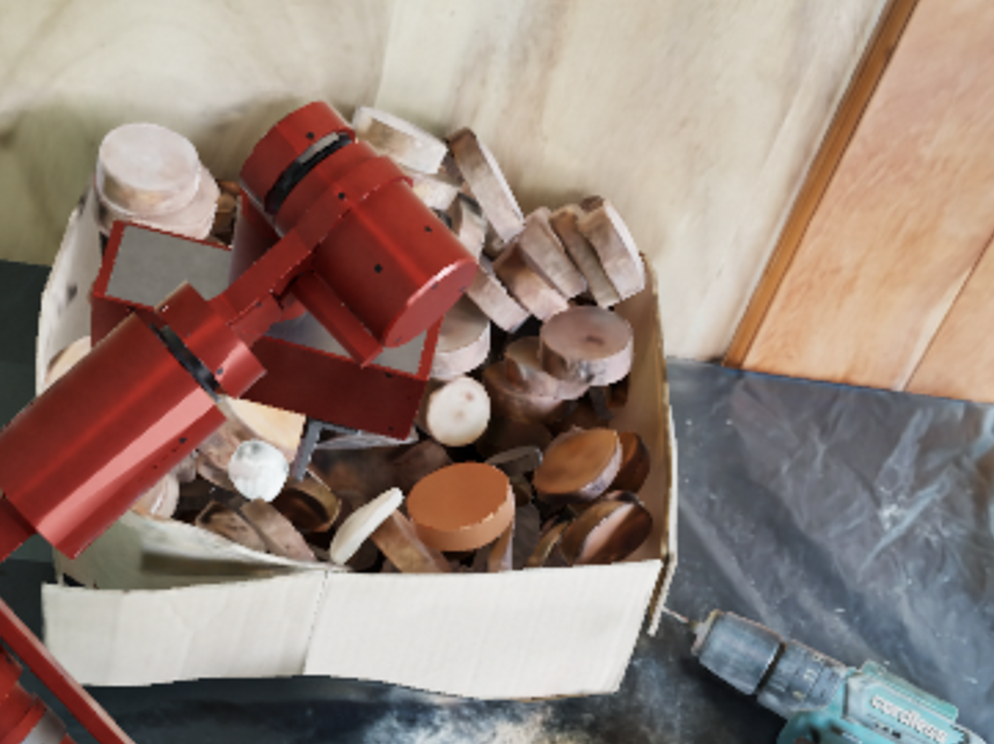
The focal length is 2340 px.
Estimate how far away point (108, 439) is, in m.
0.944
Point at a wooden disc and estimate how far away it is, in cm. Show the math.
Pixel: (155, 169)
Endpoints: (97, 169), (197, 169)
Span in the image = 197 - 97 = 100 px
True span: about 6.0 cm
Distance from the camera = focal length * true span / span in the image = 2340 * 6.0 / 100 = 140.4 cm
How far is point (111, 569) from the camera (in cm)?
137.8
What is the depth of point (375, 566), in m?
1.411
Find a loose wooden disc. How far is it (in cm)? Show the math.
Pixel: (609, 241)
Endpoints: (593, 212), (640, 291)
Span in the image = sqrt((640 - 593)^2 + (291 - 212)^2) = 92 px
True span: about 5.5 cm
Distance from the camera = focal length * true span / span in the image = 2340 * 5.5 / 92 = 139.9 cm
